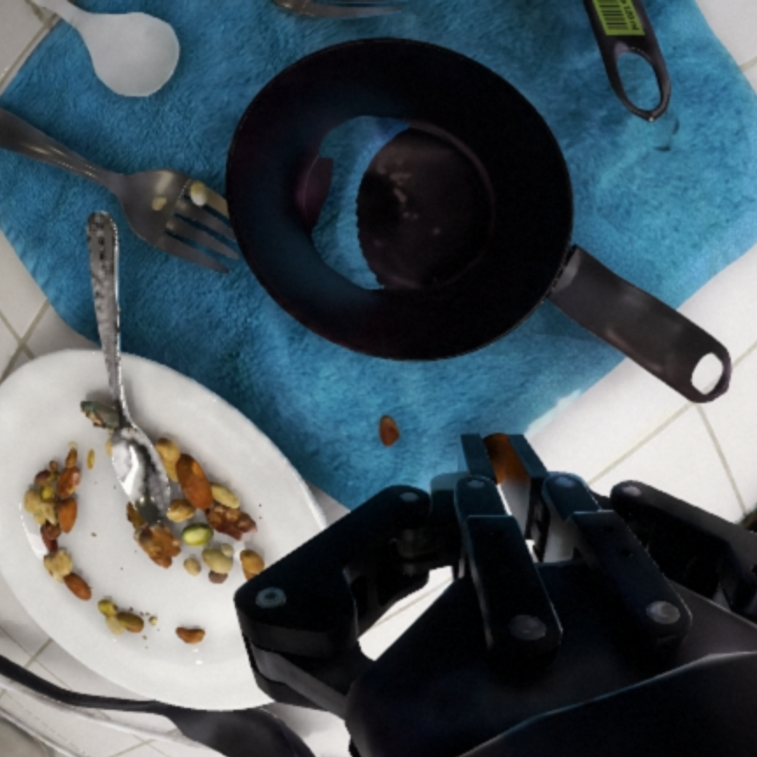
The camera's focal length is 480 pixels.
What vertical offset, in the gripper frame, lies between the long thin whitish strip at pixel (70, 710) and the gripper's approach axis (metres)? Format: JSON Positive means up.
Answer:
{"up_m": -0.232}
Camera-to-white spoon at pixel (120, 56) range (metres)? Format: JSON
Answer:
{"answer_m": 0.126}
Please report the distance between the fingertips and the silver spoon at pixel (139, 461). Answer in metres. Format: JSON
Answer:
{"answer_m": 0.146}
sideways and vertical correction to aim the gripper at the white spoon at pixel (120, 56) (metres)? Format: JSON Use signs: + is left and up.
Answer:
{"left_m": 0.146, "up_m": 0.167}
